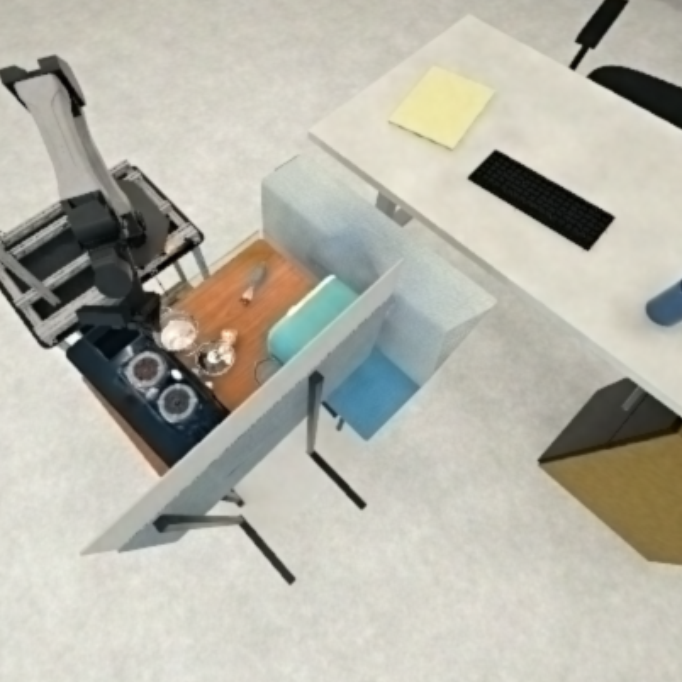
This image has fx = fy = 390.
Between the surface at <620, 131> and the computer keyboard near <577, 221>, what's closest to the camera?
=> computer keyboard near <577, 221>
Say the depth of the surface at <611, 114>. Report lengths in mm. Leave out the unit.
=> 1320
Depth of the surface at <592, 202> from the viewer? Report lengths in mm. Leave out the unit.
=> 1169
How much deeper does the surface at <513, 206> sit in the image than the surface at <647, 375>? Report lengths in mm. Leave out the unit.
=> 180
